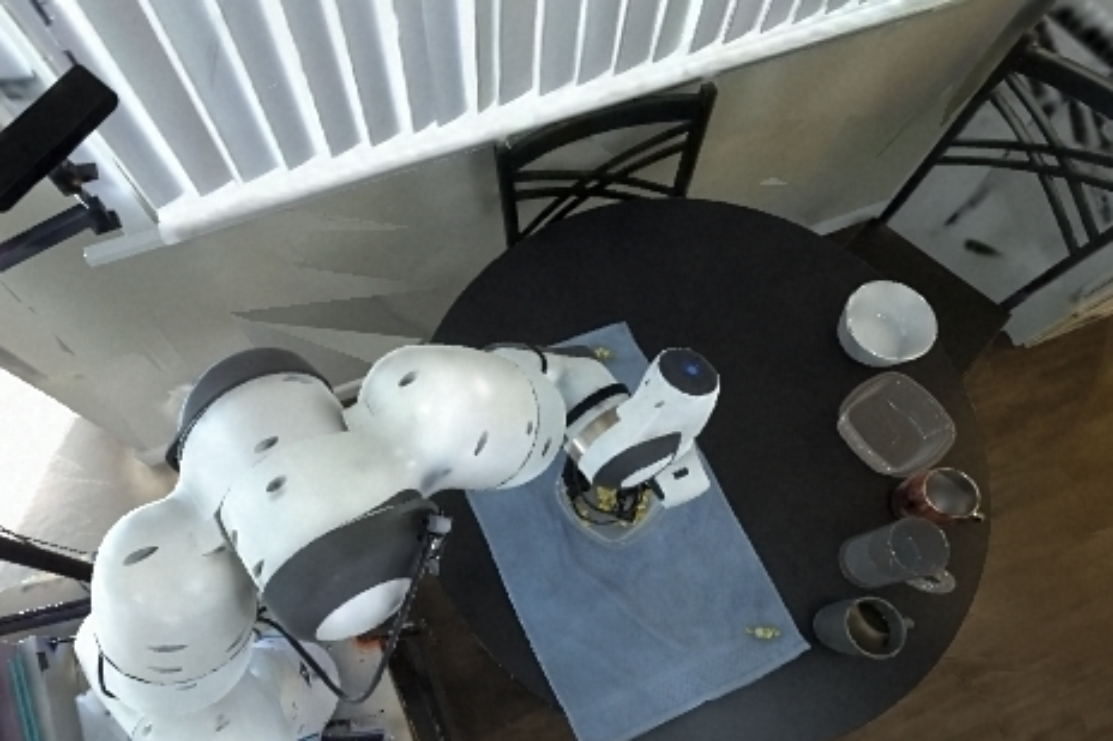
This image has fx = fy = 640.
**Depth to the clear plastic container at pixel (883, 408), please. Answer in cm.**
Its depth is about 116.9 cm.

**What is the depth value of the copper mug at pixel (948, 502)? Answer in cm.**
Somewhere near 108.6 cm.

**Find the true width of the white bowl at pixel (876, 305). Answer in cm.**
About 16.3 cm.

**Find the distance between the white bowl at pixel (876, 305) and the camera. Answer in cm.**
Roughly 121.0 cm from the viewpoint.

